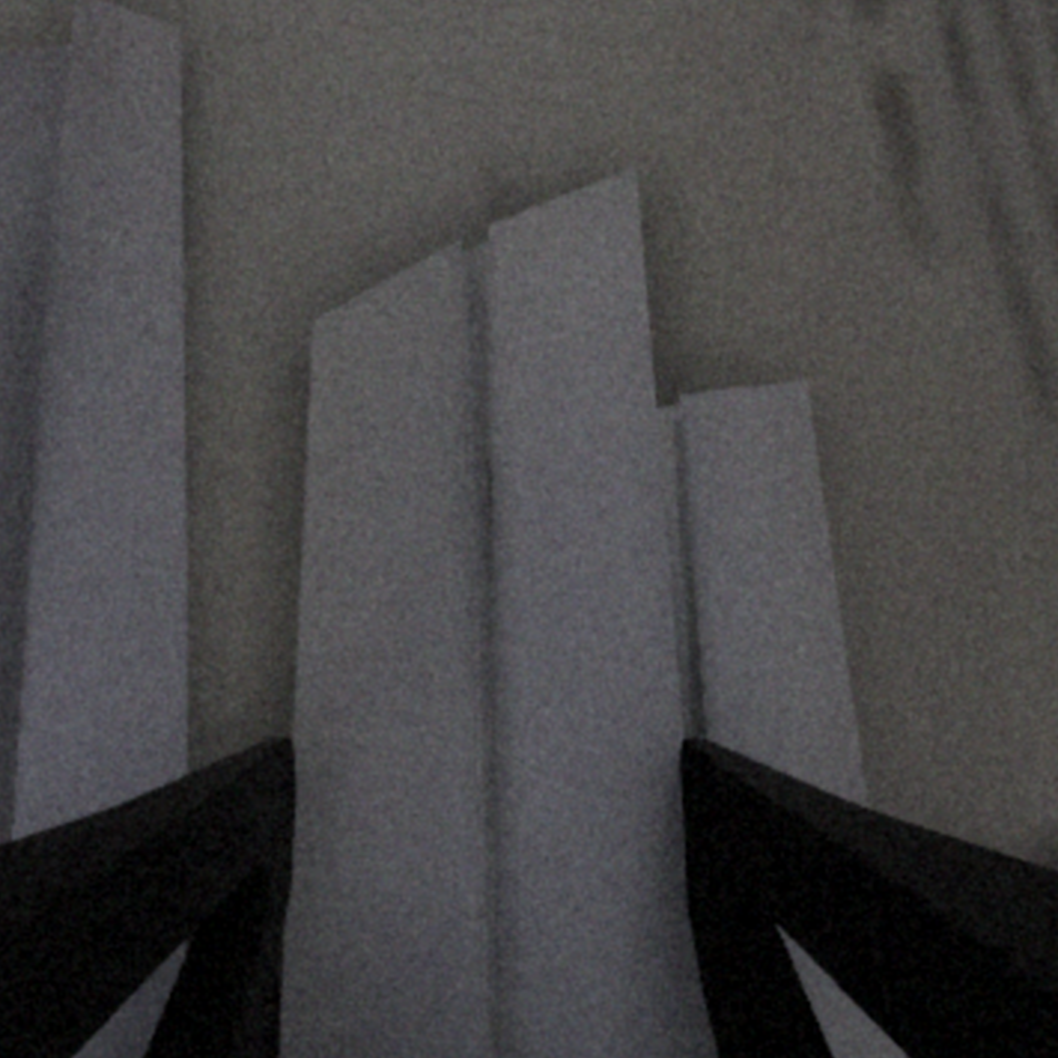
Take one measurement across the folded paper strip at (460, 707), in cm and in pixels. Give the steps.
Real size ≈ 4.5 cm
Opposite edges: (295, 707), (682, 707)
Size in pixels = 682 - 295 = 387 px
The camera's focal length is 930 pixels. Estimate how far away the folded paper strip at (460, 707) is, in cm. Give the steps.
Depth = focal length · real size / size in pixels = 930 · 4.5 / 387 = 10.8 cm
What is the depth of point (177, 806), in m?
0.074
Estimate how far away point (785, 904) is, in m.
0.073
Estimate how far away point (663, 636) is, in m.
0.110
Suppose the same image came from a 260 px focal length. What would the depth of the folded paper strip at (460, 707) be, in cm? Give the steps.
Depth = focal length · real size / size in pixels = 260 · 4.5 / 387 = 3.0 cm
